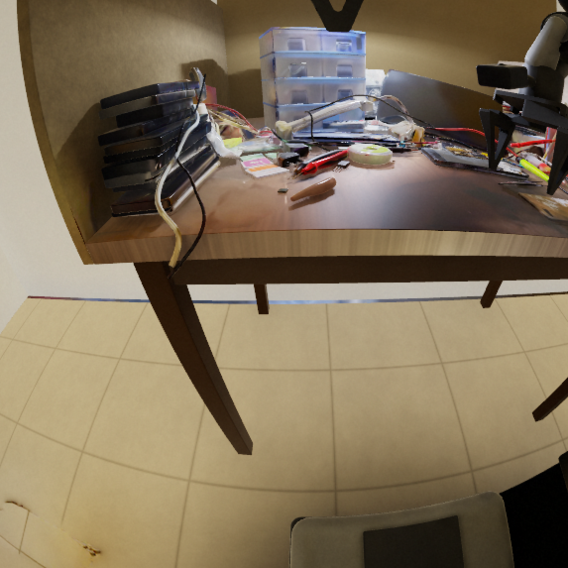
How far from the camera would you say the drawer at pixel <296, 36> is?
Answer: Roughly 38.3 centimeters.
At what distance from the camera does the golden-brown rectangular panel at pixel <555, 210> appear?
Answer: Roughly 24.1 centimeters.
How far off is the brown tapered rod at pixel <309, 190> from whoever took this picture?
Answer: Roughly 25.8 centimeters.
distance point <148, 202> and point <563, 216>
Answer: Roughly 45.4 centimeters.
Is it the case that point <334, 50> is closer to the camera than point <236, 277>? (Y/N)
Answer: N.
